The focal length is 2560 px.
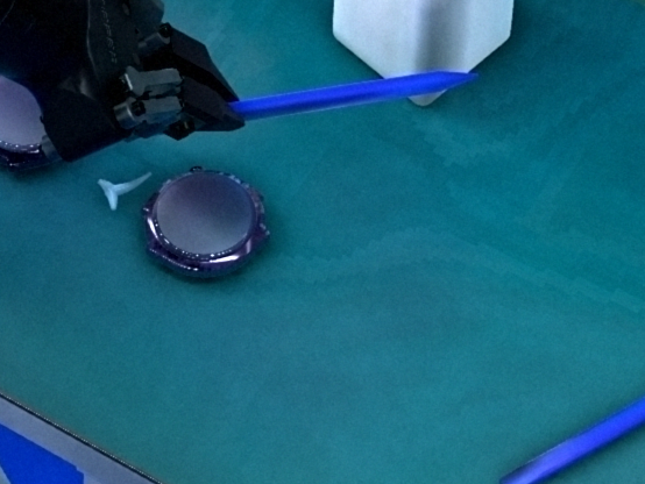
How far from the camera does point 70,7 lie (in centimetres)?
84.7

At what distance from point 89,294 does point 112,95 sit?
0.15 m

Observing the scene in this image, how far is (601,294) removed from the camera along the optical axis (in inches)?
39.70

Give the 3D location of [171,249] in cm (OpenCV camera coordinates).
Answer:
(-5.9, 0.3, 100.1)

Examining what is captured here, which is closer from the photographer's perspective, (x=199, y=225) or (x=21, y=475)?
(x=199, y=225)

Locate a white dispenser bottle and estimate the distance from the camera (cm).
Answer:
(401, 20), 101.7 cm

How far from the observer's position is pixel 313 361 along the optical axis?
99.1cm

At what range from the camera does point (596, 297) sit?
1.01 meters

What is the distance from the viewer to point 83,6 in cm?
85.3

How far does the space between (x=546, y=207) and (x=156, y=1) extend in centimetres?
20.1

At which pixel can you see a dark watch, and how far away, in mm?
(205, 219), 1008 mm

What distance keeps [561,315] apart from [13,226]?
221mm

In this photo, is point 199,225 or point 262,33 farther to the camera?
point 262,33

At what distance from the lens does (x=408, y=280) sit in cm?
101.1

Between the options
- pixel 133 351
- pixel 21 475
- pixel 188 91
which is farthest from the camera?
pixel 21 475

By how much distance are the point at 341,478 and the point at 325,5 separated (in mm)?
222

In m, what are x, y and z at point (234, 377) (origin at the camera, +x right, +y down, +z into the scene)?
(-0.034, 0.052, 0.987)

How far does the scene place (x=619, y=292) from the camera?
3.311 ft

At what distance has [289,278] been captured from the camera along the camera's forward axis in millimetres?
1011
